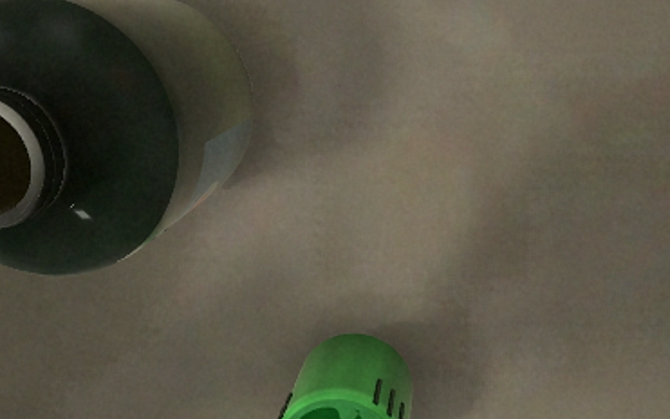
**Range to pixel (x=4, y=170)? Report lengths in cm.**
22.0 centimetres.

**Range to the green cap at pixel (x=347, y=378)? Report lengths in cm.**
23.7 centimetres.

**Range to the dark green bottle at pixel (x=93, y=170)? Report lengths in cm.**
17.5 centimetres.

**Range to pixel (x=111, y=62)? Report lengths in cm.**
17.4 centimetres.

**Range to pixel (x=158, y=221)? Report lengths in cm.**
18.6 centimetres.

